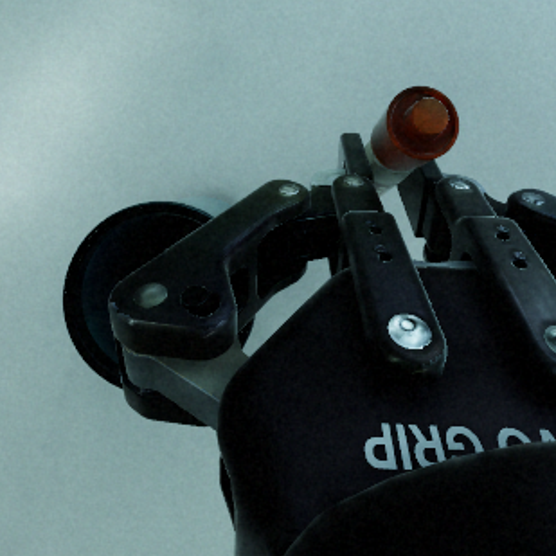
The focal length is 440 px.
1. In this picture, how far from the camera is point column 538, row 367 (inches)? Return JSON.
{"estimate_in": 2.8}
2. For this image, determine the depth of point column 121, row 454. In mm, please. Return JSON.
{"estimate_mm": 383}
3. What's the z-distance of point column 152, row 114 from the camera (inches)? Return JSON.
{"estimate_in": 12.3}
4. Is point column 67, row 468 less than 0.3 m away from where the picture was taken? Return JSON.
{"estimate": false}
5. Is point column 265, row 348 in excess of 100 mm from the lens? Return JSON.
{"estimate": false}
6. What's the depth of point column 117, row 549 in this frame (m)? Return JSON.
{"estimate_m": 0.403}
